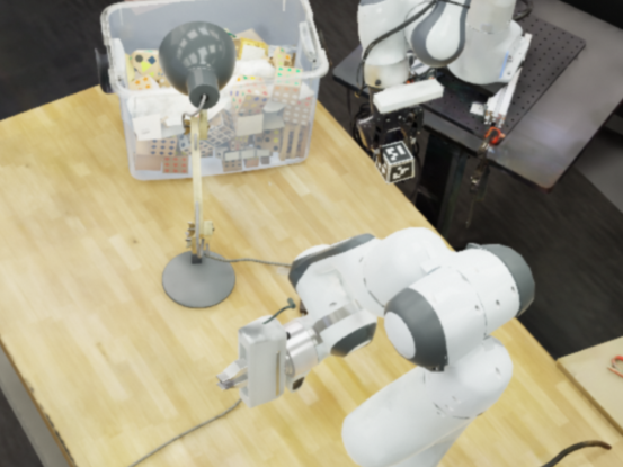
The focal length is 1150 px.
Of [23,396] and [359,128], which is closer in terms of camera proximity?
[359,128]

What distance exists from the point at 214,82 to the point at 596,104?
3.426 feet

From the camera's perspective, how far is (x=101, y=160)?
2566 millimetres

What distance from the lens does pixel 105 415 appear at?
7.073 feet

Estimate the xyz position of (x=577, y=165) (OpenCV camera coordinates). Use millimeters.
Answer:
(852, -217, 3670)

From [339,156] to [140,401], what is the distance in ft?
2.501

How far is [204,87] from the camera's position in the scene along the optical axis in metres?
2.126

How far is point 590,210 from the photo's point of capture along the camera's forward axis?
3.547m

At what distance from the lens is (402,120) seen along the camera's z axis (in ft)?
7.588

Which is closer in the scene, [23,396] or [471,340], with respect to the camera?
[471,340]

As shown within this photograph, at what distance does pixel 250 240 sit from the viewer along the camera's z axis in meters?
2.446

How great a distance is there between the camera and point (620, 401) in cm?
222.3

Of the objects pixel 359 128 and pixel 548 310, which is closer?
pixel 359 128

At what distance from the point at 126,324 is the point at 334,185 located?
0.574 metres

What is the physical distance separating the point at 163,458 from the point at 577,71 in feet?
4.619

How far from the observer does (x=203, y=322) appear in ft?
7.558

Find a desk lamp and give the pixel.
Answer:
(193, 279)

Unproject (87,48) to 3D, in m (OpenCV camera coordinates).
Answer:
(-0.752, -0.620, 3.874)
